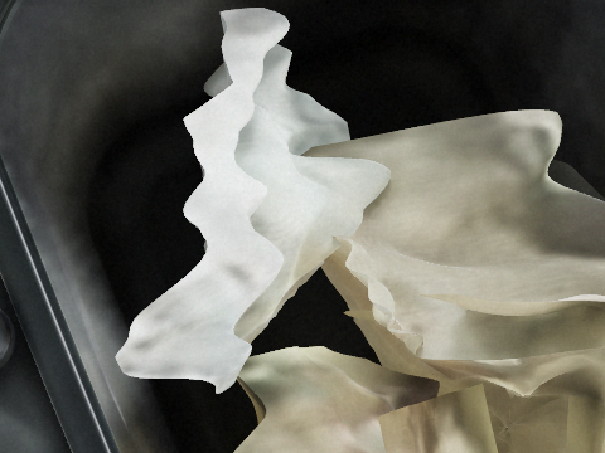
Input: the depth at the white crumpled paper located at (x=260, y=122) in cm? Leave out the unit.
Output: 47.3
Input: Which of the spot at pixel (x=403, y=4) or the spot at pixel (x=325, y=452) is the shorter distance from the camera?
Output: spot at pixel (x=325, y=452)
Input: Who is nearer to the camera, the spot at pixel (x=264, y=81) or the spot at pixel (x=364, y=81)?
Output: spot at pixel (x=264, y=81)
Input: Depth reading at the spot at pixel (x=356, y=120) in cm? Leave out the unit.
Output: 59.4
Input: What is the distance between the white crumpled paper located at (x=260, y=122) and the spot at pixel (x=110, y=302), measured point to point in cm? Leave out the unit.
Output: 9.4
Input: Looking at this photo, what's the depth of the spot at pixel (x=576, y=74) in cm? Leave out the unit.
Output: 50.2
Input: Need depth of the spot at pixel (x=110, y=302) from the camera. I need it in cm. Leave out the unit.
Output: 55.3
